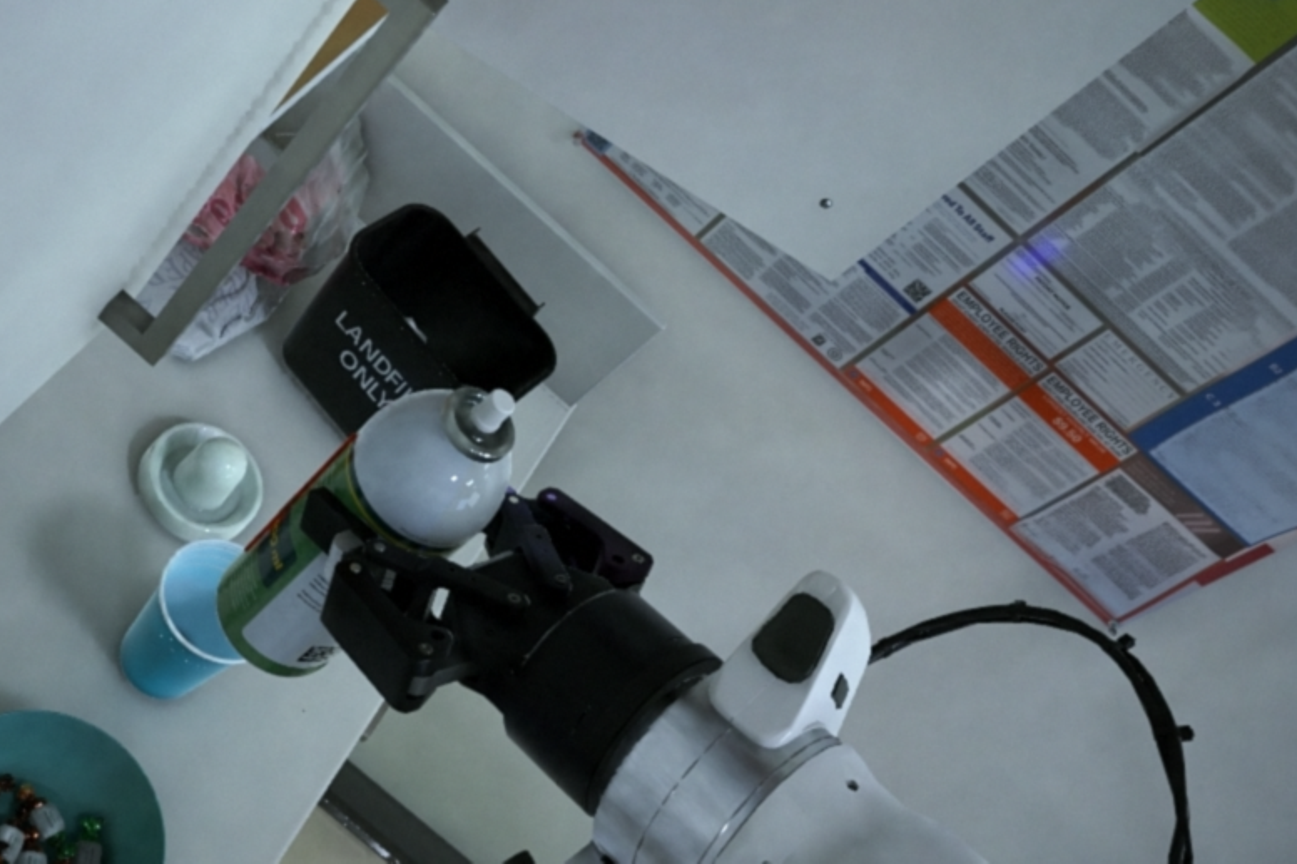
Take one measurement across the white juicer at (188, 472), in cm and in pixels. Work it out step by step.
Physical span ≈ 9.8 cm
Edges: (156, 439), (243, 527)
Span in pixels = √((243 - 156)² + (527 - 439)²) = 124 px
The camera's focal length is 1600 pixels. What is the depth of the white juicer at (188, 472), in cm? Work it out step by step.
Depth = focal length × physical span / span in pixels = 1600 × 9.8 / 124 = 126.5 cm
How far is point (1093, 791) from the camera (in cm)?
161.2
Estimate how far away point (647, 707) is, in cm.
57.1
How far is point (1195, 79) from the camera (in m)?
1.16
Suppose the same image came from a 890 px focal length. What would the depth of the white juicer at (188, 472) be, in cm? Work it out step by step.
Depth = focal length × physical span / span in pixels = 890 × 9.8 / 124 = 70.3 cm
